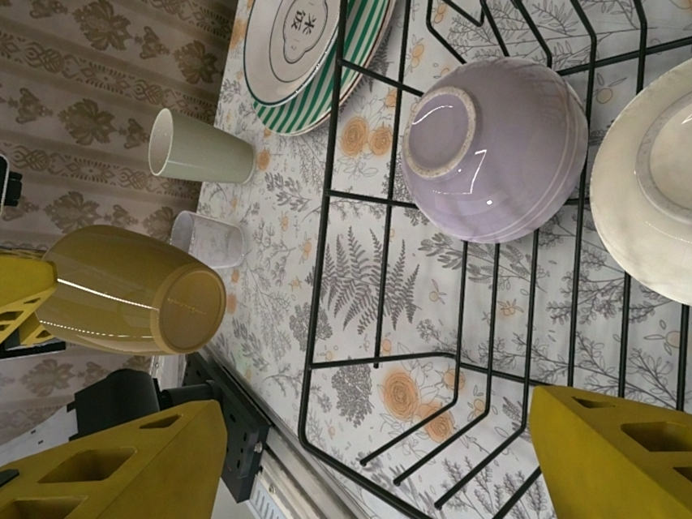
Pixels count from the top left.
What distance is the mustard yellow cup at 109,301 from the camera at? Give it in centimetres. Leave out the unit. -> 21.6
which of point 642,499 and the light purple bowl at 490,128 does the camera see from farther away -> light purple bowl at 490,128
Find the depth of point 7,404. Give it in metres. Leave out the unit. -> 0.707
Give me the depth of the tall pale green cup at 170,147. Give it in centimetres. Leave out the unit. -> 49.4
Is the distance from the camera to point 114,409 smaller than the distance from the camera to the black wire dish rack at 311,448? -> Nope.
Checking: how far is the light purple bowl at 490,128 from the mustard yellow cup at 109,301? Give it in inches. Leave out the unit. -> 8.3
